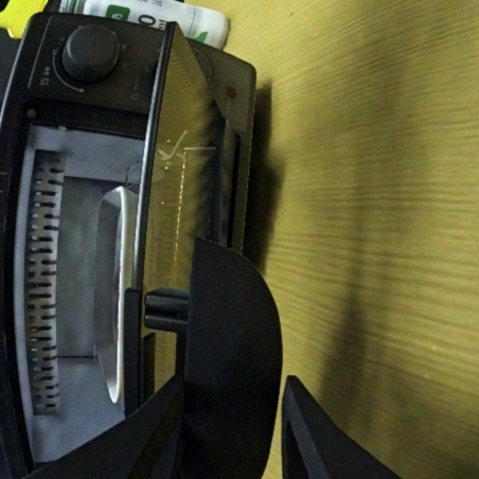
Input: Where do I need to move, side to side and up and down, to be pointing at pixel <422, 12>? Answer in a sentence.
Output: Aiming the tool tip at pixel <422, 12> without moving forward requires 3.7 inches to the right and 5.9 inches up.
Input: Sideways move to line up with pixel <71, 330>, please. Answer in a sentence.
Output: The side-to-side move that centers the gripper on pixel <71, 330> is 9.3 inches to the left.
Input: How far forward is pixel <429, 357>, measured from the fingertips along where the gripper points? Answer in a sentence.
Output: Only counting the approach direction, pixel <429, 357> is forward of the fingertip plane by 0.9 inches.
Input: Relative to the hand, does pixel <429, 357> fall on the left or right? Answer in a sentence.
Output: The lateral correction needed for pixel <429, 357> is to the right.
